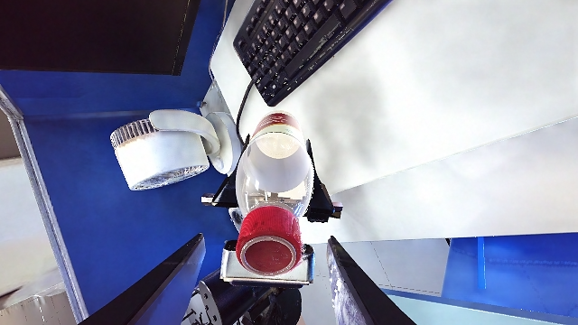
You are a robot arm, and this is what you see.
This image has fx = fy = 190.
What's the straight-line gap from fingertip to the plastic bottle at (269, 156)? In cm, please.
5.4 cm

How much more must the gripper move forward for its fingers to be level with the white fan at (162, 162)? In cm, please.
32.9 cm

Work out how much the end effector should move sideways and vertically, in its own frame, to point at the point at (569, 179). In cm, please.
right: 31.3 cm; down: 1.8 cm

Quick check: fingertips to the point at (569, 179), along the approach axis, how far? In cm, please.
10.2 cm

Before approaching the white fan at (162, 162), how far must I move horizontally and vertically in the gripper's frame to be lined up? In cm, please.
left: 28.0 cm; down: 9.8 cm

